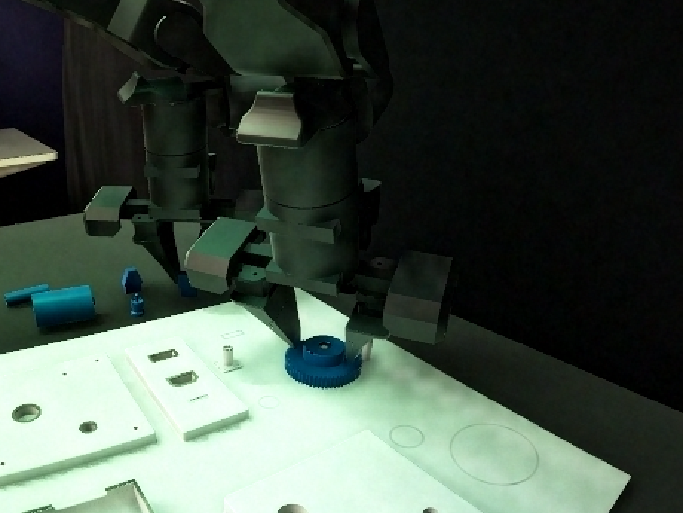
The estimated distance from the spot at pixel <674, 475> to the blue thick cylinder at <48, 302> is 21 inches.
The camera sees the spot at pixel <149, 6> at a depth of 13 inches.
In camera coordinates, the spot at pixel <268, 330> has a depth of 17 inches.
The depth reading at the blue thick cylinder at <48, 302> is 15 inches.
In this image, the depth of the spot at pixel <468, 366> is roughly 16 inches.
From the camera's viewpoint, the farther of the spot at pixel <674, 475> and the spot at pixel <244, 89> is the spot at pixel <244, 89>.
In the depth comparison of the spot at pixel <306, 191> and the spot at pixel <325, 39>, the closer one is the spot at pixel <325, 39>.
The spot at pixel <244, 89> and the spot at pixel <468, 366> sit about 12 inches from each other.
